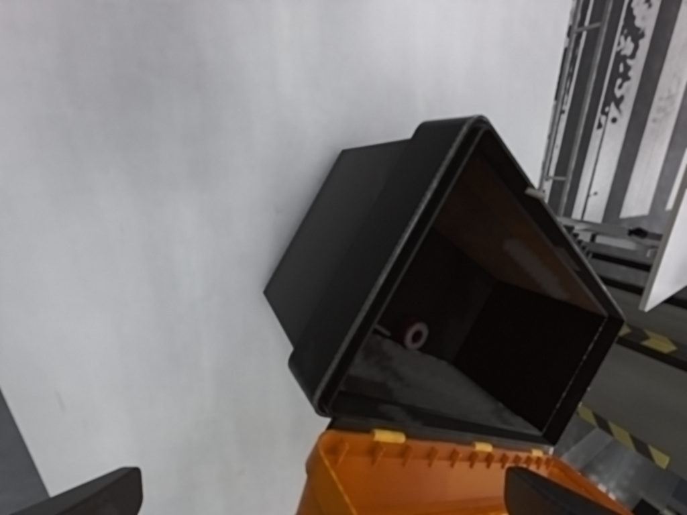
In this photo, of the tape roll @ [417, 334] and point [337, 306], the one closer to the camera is point [337, 306].
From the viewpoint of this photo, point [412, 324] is 37.6 centimetres away.
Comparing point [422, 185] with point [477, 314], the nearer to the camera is point [422, 185].
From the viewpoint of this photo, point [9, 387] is 21.3 centimetres away.
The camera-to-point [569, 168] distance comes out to 139.0 centimetres.
